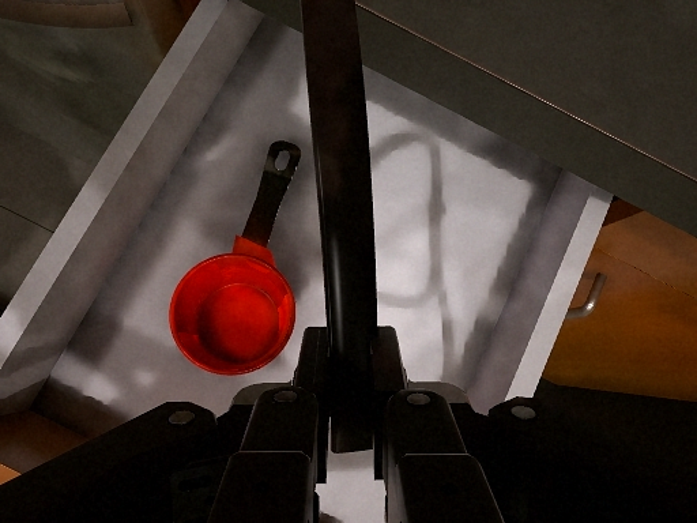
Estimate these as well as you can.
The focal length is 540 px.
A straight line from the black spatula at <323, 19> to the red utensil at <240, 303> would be 20 cm long.
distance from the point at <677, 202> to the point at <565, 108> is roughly 7 cm
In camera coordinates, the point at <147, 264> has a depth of 31 cm.
